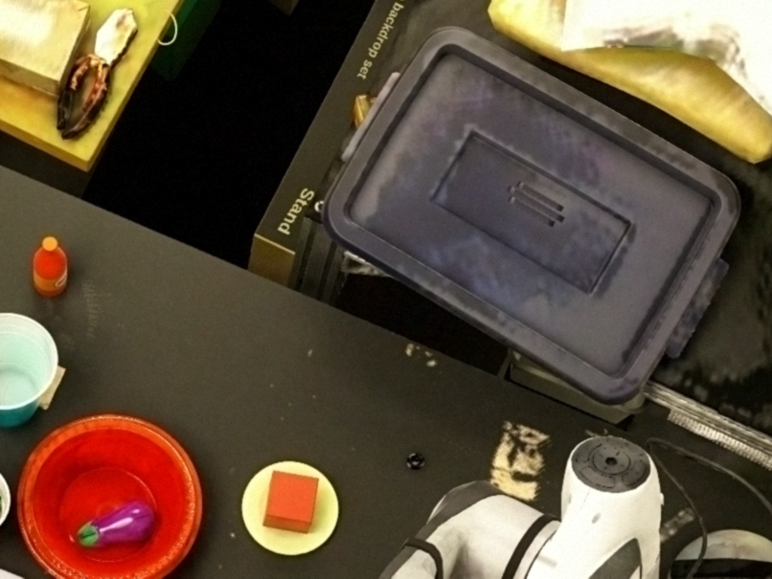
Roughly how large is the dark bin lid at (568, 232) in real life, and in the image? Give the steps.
Actual span ≈ 39.1 cm
Opposite edges: (367, 112), (702, 313)
Span in pixels = √((702 - 367)² + (313 - 112)²) = 391 px
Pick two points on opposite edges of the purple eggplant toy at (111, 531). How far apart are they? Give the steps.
Actual span ≈ 7.6 cm
Opposite edges: (82, 545), (153, 513)
Span in pixels = √((153 - 82)² + (545 - 513)²) = 78 px
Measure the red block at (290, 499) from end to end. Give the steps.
Actual span ≈ 6.0 cm
Opposite edges: (285, 530), (295, 473)
Span in pixels = √((295 - 285)² + (530 - 473)²) = 58 px
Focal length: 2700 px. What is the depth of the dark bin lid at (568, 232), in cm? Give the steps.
Depth = focal length × actual span / span in pixels = 2700 × 39.1 / 391 = 270.0 cm
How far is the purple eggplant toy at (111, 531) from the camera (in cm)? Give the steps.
Depth = focal length × actual span / span in pixels = 2700 × 7.6 / 78 = 263.1 cm
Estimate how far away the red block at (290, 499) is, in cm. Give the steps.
Depth = focal length × actual span / span in pixels = 2700 × 6.0 / 58 = 279.3 cm
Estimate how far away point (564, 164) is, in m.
2.717
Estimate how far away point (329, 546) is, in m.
2.687
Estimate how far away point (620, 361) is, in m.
2.690
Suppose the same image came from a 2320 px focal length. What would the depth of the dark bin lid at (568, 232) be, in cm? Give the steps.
Depth = focal length × actual span / span in pixels = 2320 × 39.1 / 391 = 232.0 cm
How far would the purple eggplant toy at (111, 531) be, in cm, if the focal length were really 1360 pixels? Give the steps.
Depth = focal length × actual span / span in pixels = 1360 × 7.6 / 78 = 132.5 cm
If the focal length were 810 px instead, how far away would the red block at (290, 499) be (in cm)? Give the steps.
Depth = focal length × actual span / span in pixels = 810 × 6.0 / 58 = 83.8 cm
